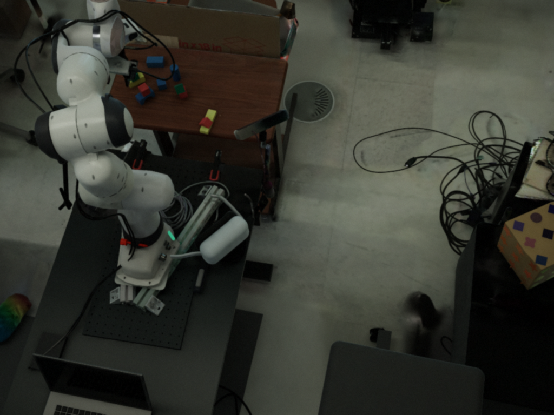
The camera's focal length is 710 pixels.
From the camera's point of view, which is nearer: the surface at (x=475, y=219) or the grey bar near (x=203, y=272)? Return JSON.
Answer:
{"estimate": "grey bar near (x=203, y=272)"}
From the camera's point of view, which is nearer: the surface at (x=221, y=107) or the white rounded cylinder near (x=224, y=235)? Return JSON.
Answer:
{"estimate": "white rounded cylinder near (x=224, y=235)"}
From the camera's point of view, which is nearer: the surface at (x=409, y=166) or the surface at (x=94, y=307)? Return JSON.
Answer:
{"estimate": "surface at (x=94, y=307)"}
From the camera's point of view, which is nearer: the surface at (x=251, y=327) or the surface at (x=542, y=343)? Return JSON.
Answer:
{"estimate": "surface at (x=542, y=343)"}
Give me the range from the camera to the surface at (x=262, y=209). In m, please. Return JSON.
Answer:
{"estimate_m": 2.30}
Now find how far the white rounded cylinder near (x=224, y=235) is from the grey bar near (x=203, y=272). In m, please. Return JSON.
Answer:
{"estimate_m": 0.17}
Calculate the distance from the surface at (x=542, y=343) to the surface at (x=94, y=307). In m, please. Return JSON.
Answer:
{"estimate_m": 1.46}
